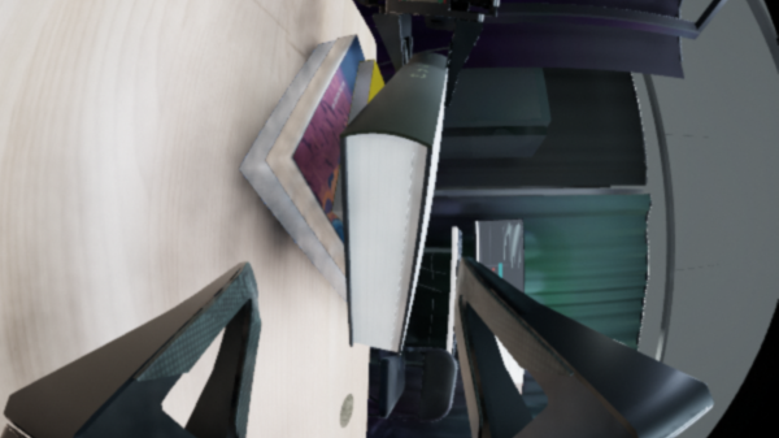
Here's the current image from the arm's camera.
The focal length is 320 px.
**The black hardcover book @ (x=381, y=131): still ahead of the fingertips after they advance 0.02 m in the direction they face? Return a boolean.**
true

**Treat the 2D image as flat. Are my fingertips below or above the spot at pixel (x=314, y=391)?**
above

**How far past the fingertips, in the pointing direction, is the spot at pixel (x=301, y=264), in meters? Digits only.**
0.130

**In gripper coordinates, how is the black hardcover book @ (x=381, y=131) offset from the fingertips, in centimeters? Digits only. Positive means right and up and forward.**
[1.0, 3.7, 3.3]

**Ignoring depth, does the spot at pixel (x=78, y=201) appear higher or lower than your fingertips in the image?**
higher

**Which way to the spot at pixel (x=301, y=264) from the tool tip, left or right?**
left

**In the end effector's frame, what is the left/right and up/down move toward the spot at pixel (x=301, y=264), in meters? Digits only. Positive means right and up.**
[-0.046, -0.111]

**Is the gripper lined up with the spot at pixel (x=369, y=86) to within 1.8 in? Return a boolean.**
true

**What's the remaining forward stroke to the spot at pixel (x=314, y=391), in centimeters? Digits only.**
6.9

